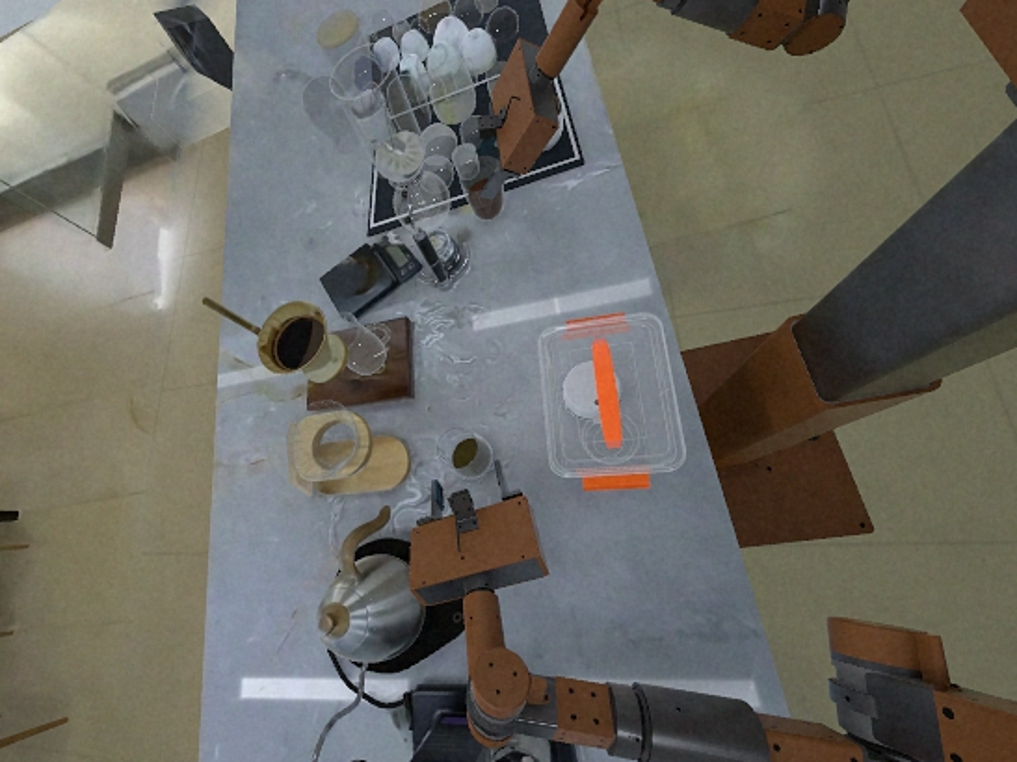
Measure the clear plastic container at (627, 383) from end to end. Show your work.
Actual size ≈ 21.1 cm
Edge pixels: (603, 317), (618, 475)
Apparent size = √((618 − 603)² + (475 − 317)²) = 159 px
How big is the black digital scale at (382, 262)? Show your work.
Actual size ≈ 19.0 cm
Edge pixels: (332, 304), (406, 247)
Apparent size = √((406 − 332)² + (304 − 247)²) = 93 px
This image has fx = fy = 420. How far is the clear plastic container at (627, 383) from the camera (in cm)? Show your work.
Distance = focal length × actual size / apparent size = 420 × 21.1 / 159 = 55.7 cm
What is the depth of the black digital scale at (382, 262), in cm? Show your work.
Distance = focal length × actual size / apparent size = 420 × 19.0 / 93 = 85.8 cm
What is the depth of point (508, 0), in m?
0.96
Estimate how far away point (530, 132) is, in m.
0.60
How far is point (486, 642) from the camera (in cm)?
41.3
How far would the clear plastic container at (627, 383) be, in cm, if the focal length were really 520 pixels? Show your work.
Distance = focal length × actual size / apparent size = 520 × 21.1 / 159 = 69.0 cm
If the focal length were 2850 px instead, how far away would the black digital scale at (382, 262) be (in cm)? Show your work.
Distance = focal length × actual size / apparent size = 2850 × 19.0 / 93 = 582.3 cm
